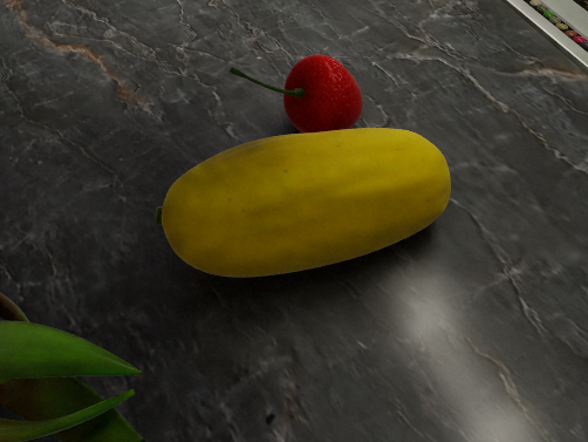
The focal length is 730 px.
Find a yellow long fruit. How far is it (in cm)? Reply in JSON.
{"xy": [285, 206], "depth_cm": 26.5}
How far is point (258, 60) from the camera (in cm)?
42.0
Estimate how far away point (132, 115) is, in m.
0.38
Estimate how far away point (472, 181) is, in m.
0.34
